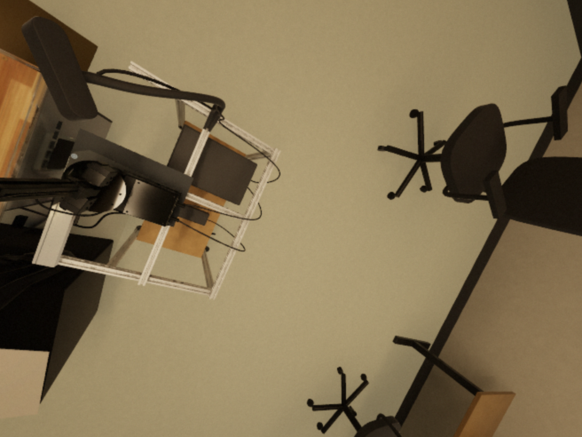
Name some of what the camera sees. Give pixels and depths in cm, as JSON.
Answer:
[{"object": "black box", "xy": [5, 343], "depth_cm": 55.1}]

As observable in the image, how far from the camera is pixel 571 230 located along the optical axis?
3.420ft

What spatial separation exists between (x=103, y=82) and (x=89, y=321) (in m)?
1.145

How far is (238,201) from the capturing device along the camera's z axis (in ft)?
2.535

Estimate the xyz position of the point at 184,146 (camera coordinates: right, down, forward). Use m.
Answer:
(-0.336, -0.213, 0.671)

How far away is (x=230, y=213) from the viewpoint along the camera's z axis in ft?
2.351

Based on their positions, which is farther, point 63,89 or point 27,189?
point 27,189

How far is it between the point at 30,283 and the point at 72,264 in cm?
12.6

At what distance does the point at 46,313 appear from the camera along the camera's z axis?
1.900 feet

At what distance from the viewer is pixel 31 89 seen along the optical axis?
0.470m

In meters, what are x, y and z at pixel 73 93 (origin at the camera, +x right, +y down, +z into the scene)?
(-0.239, -0.133, 0.239)

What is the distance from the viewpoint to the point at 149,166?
563 mm

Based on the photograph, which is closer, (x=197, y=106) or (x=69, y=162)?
(x=69, y=162)

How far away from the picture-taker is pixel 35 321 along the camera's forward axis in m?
0.571

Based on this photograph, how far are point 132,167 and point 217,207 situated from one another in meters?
0.237

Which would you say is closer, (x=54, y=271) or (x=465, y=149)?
(x=54, y=271)

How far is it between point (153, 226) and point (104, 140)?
49.7 centimetres

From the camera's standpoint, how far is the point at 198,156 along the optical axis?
623 mm
